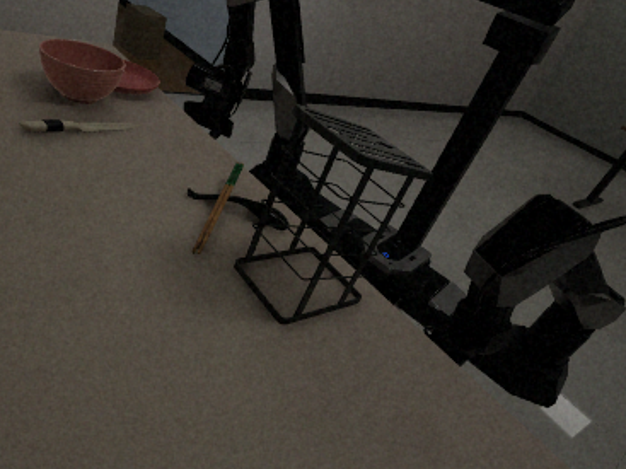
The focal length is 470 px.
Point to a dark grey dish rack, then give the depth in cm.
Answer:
(417,169), 50.2 cm

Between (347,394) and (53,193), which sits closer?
(347,394)

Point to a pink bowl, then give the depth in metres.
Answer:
(62,65), 0.729 metres

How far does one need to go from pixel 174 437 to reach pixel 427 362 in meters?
0.324

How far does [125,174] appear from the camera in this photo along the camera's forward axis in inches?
26.30

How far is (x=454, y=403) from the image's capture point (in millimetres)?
541

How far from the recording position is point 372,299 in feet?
2.123

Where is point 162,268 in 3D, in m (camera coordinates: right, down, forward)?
(-0.177, 0.040, 0.534)

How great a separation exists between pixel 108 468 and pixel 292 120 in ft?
2.800

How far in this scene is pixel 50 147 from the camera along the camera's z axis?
0.652 m

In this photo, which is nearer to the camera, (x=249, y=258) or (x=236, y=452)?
(x=236, y=452)

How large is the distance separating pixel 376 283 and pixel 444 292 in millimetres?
142

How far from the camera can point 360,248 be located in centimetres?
106.4

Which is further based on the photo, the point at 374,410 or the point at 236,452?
the point at 374,410

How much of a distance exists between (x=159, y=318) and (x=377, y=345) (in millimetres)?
259

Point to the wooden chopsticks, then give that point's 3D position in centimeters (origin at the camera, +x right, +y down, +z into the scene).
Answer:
[237,167], at (-12.2, -10.6, 74.8)

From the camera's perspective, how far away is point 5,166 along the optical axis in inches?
22.71

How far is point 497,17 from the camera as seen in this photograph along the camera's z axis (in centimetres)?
83.6

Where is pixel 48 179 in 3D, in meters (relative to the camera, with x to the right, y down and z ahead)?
(-0.350, -0.072, 0.588)

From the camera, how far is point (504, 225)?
0.651 m
